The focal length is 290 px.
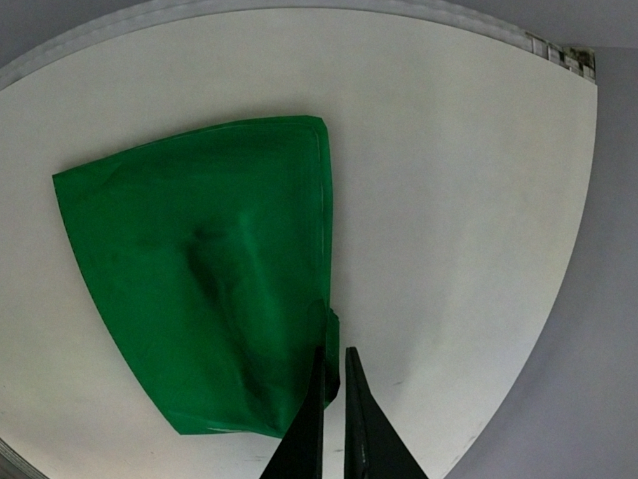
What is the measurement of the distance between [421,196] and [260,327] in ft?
0.298

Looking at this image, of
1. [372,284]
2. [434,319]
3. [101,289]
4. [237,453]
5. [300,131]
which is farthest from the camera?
[237,453]

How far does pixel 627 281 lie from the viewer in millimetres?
137

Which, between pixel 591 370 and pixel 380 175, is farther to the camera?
pixel 591 370

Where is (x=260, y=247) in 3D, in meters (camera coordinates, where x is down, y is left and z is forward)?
(0.003, 0.019, 0.092)

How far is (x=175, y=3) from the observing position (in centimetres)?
10.5

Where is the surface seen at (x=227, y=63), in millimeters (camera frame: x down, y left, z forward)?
(-65, 34, 90)

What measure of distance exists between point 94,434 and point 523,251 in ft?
1.225

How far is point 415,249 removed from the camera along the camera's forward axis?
13.8cm

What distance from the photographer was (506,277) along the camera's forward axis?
16.3cm

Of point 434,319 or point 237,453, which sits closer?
point 434,319

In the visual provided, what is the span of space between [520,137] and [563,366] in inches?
9.72

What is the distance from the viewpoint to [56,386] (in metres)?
0.132

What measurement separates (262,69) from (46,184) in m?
0.110

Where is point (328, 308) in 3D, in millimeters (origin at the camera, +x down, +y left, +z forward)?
(25, -3, 103)

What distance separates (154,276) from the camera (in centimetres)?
10.3

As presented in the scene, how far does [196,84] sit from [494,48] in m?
0.137

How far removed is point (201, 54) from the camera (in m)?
0.086

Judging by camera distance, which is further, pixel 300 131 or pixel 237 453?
pixel 237 453

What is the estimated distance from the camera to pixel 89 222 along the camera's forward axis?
0.298 feet

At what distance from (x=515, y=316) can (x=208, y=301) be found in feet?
0.709

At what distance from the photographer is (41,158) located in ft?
0.272

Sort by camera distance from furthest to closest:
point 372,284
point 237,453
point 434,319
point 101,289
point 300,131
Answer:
1. point 237,453
2. point 434,319
3. point 372,284
4. point 101,289
5. point 300,131
